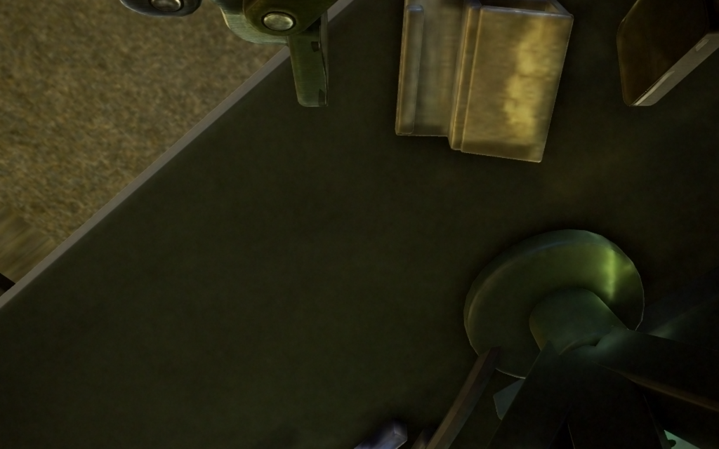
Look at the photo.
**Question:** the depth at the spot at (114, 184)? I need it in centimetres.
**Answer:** Approximately 109.6cm.

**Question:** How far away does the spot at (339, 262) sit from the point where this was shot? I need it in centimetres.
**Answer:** Approximately 23.1cm.

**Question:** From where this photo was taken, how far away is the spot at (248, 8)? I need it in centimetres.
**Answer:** Approximately 10.7cm.

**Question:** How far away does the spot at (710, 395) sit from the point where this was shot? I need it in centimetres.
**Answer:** Approximately 16.9cm.

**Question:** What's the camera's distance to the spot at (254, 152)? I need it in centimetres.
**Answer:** Approximately 20.5cm.

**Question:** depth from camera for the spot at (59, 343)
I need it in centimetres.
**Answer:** Approximately 25.2cm.

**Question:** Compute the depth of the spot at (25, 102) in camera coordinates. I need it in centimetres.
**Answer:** Approximately 100.4cm.

